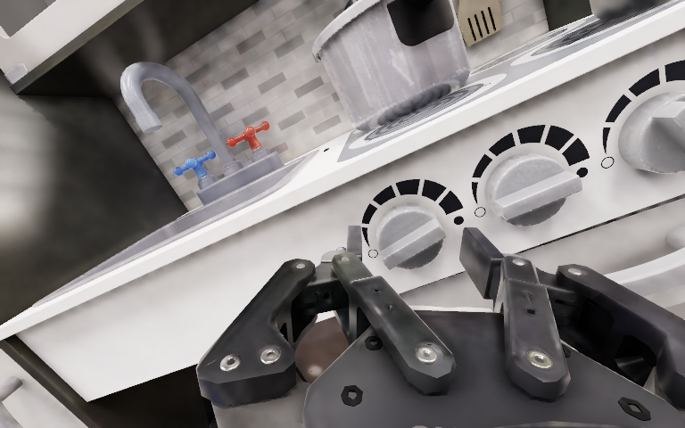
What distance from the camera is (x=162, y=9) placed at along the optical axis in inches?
11.61

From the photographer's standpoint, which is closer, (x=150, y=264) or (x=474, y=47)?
(x=150, y=264)

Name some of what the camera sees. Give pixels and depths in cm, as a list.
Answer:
- grey pot (409,59): 21.3 cm

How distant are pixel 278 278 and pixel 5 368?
0.331 m

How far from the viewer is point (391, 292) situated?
9.1 centimetres

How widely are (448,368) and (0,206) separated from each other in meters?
0.397

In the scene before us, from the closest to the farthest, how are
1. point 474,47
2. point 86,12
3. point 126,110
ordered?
1. point 86,12
2. point 474,47
3. point 126,110

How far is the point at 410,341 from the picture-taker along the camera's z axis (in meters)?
0.071

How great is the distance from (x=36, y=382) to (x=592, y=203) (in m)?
0.460

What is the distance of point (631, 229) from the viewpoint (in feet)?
0.571

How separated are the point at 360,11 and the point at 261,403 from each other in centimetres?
23.5

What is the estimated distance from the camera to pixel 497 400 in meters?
0.064

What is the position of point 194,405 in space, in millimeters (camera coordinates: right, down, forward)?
(-187, 242, 360)

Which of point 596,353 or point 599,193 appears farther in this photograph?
point 599,193

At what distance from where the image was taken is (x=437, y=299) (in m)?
0.203

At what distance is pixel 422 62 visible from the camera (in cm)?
21.4

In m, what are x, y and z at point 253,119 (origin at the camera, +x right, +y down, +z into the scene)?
(-0.133, -0.141, 0.425)

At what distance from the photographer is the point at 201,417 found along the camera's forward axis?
1.184 ft
